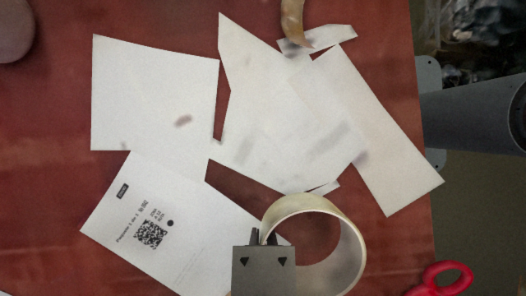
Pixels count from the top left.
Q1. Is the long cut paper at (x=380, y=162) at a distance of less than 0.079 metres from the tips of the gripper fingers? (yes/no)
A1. no

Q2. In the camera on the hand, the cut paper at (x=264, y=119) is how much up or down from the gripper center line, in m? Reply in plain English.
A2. Target offset 0.118 metres up.

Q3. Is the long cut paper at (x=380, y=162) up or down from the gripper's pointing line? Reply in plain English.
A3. Move up.

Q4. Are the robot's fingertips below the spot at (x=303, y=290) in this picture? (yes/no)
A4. No.

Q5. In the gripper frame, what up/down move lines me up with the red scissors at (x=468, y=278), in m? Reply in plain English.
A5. Shift 0.061 metres down.

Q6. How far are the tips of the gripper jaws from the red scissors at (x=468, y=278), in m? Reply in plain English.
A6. Around 0.244 metres to the red scissors at (x=468, y=278).

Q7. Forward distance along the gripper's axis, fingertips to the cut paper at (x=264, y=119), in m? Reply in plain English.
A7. About 0.042 metres along the axis.

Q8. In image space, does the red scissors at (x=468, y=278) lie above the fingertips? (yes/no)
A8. No.

